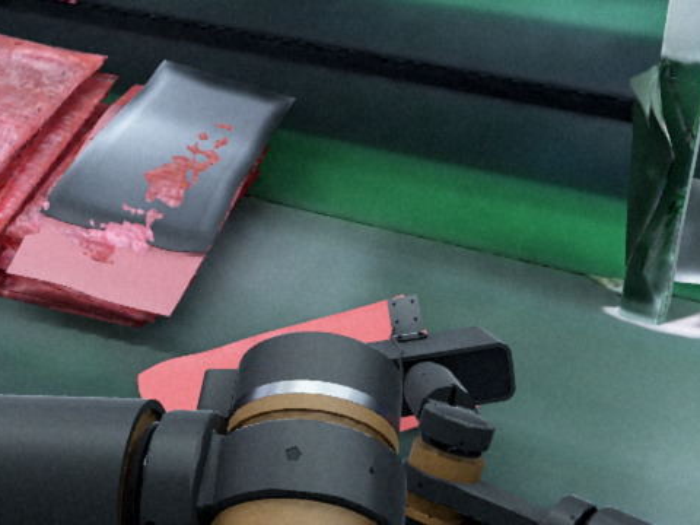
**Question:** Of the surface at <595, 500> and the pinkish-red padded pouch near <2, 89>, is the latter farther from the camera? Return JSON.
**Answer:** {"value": true}

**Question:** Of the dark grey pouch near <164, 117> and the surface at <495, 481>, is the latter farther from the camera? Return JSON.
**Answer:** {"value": false}

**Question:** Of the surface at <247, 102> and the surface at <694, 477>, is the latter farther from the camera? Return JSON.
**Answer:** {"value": false}

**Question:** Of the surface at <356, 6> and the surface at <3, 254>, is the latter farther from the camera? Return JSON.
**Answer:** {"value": false}

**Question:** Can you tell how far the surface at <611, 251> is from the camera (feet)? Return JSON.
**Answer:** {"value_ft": 4.0}

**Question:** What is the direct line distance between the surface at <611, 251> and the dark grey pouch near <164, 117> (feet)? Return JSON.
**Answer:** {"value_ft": 1.8}

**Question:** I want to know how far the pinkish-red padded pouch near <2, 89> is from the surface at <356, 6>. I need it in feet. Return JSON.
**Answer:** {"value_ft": 1.9}

